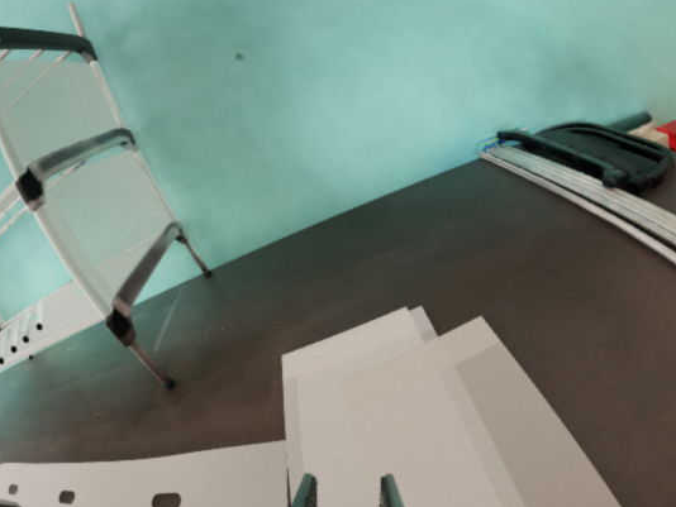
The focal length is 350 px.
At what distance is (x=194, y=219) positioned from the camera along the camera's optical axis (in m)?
0.598

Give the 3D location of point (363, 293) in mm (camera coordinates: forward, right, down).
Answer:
(403, 30, 47)

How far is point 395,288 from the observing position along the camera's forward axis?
0.388 m

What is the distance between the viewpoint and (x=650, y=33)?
49.7 centimetres

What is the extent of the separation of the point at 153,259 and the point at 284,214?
0.820 feet

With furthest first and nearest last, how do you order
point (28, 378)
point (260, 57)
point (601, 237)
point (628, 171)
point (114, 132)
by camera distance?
1. point (28, 378)
2. point (260, 57)
3. point (114, 132)
4. point (628, 171)
5. point (601, 237)

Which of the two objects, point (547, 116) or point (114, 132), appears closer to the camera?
point (114, 132)

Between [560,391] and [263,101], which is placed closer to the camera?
[560,391]

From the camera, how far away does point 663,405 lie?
0.489 ft

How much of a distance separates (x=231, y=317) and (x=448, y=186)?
40.1cm

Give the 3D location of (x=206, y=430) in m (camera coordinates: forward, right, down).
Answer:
(0.305, -0.134, 0.179)

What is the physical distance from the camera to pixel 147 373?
1.398 feet

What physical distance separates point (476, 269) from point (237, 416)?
0.961 ft

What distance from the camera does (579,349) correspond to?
0.225 m

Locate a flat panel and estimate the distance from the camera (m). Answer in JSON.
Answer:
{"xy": [343, 470], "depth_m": 0.222}

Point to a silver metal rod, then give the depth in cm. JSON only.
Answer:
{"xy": [666, 252], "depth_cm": 23.6}

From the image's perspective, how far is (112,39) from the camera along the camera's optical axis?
426mm

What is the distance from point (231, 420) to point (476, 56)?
26.12 inches

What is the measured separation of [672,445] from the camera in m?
0.124
